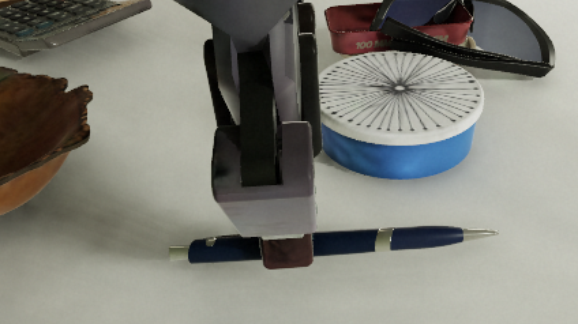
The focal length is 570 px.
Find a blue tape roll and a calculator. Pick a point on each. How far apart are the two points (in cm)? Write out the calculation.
Blue tape roll: pixel (386, 157), depth ≈ 31.6 cm
Calculator: pixel (74, 8), depth ≈ 49.6 cm
Offset in the image plane ≈ 28.7 cm
Depth offset = 49.6 − 31.6 = 18.0 cm
Straight-line distance = √(offset in the image plane² + depth offset²) = √(28.7² + 18.0²) = 33.9 cm
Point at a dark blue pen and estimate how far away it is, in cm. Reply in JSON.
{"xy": [382, 241], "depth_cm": 24.8}
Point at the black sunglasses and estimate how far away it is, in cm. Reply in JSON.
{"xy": [500, 19], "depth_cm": 41.7}
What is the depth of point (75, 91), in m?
0.32
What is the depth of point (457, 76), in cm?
35.0
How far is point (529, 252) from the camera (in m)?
0.28
